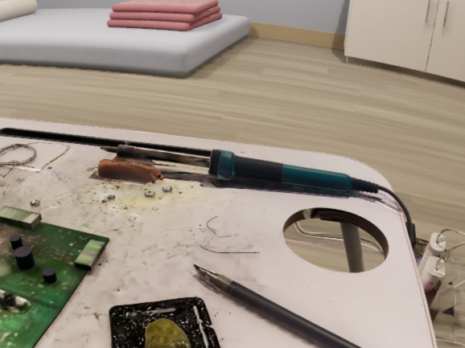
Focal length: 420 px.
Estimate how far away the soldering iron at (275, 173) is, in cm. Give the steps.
Physical size ≈ 24.3 cm
Opposite edges: (116, 147), (378, 190)
Apparent size = √((378 − 116)² + (190 − 147)²) = 266 px
Depth = focal length × physical size / apparent size = 420 × 24.3 / 266 = 38.4 cm
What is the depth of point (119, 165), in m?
0.364
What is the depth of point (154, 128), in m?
1.119
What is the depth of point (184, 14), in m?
1.758
